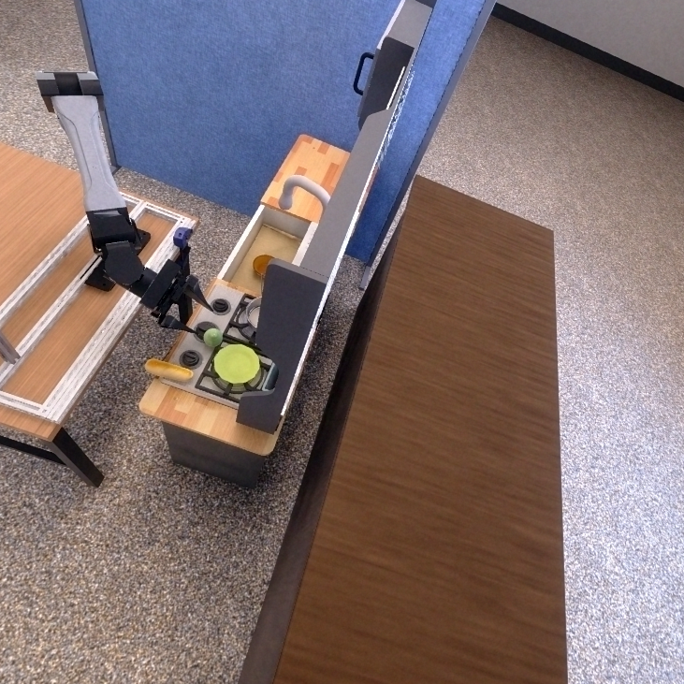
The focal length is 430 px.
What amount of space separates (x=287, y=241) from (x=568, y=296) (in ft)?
5.348

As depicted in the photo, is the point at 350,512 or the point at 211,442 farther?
the point at 211,442

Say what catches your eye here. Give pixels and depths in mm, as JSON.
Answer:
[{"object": "yellow green plate", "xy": [237, 366], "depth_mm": 941}, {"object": "yellow bread", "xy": [170, 371], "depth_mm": 897}, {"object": "microwave door", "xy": [359, 67], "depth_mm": 957}, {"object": "tap spout", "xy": [294, 179], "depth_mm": 1001}]

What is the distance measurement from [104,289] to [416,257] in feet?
2.469

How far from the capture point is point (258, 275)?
1.247 m

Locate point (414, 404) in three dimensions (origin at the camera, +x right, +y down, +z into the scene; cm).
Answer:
(15.0, 12.9, 87.5)

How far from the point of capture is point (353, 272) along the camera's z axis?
6.364 ft

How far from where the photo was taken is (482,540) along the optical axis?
2.508 feet

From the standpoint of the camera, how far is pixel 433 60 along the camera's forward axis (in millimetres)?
1243

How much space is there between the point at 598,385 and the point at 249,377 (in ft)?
5.692

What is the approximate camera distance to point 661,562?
62.26 inches

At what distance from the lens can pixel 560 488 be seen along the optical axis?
0.859m

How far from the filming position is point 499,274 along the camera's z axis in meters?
1.149

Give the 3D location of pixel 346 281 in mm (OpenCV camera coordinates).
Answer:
(21, -270, 1904)

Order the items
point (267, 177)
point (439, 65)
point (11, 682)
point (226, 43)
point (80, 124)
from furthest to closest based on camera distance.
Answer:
point (267, 177)
point (226, 43)
point (439, 65)
point (11, 682)
point (80, 124)

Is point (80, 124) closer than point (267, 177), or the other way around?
point (80, 124)

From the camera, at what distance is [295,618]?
0.633 metres

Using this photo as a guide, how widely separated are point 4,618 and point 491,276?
1506 millimetres
